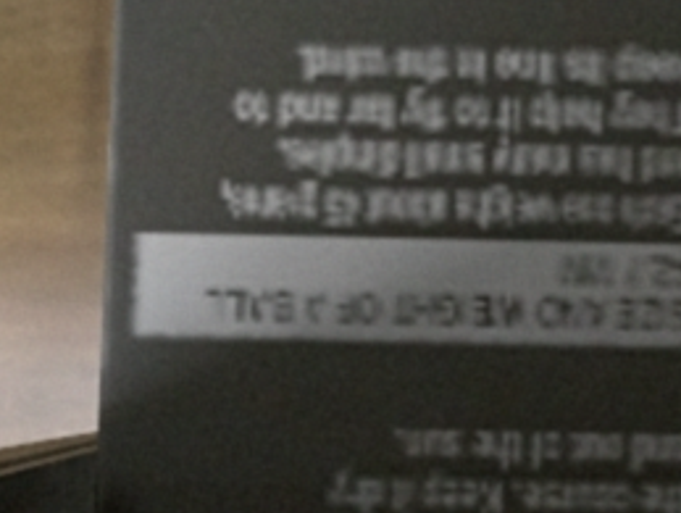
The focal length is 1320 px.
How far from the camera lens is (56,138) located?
187 mm

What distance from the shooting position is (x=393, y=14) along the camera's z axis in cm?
8.8

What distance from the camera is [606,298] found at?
0.279 feet

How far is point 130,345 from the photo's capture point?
0.286ft

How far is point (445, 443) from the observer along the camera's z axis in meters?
0.085

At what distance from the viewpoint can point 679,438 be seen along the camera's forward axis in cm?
8.4

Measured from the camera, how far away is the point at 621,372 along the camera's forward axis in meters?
0.085

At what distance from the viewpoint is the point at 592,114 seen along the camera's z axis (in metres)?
0.086

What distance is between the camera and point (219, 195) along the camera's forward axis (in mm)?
88
